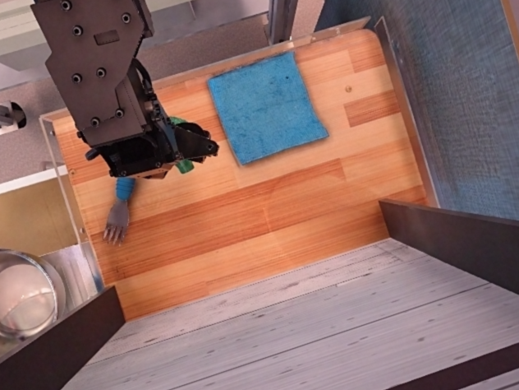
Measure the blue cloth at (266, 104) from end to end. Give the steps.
Physical size ≈ 10.7 cm
Endpoints: (253, 63), (282, 150)
Size in the image = √((282 − 253)² + (150 − 63)²) = 92 px
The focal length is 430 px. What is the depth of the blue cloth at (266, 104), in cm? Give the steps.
Distance = focal length × physical size / size in the image = 430 × 10.7 / 92 = 50.0 cm
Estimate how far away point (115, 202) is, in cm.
48.9
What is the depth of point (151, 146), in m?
0.272
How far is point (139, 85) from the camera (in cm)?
24.3
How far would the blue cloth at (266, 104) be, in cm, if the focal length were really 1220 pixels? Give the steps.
Distance = focal length × physical size / size in the image = 1220 × 10.7 / 92 = 141.9 cm
